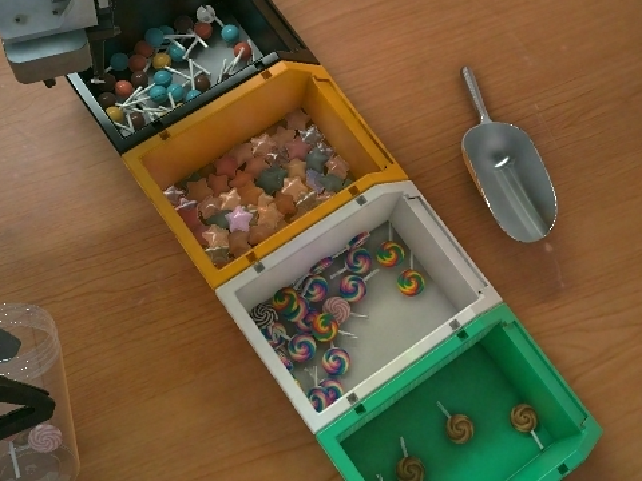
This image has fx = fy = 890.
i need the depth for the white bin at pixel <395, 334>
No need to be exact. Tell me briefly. It's about 0.70 m away.
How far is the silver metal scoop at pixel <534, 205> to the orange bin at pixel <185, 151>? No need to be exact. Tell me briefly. My estimate is 0.28 m.
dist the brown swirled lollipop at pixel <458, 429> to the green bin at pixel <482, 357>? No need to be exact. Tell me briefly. Best guess: 0.06 m.
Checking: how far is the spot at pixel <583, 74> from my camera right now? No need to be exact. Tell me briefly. Approximately 0.78 m.
